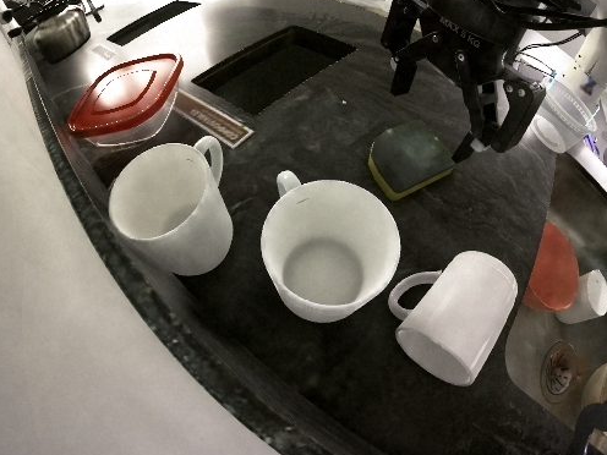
The food container located at 145,129 appears at a camera distance of 28.2 centimeters.
The sponge located at 403,154 is at a depth of 26.9 centimeters.
Checking the spot at 191,3 against the white upright mug located at 187,199, the one with less depth is the white upright mug located at 187,199.
